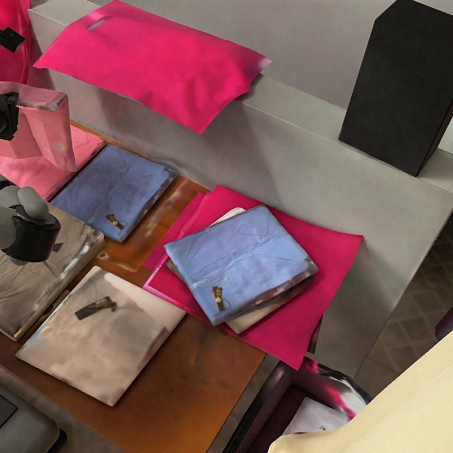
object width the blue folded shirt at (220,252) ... 0.29 m.
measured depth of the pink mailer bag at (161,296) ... 1.32 m.
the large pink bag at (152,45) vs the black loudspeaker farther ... The large pink bag.
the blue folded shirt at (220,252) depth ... 1.36 m.
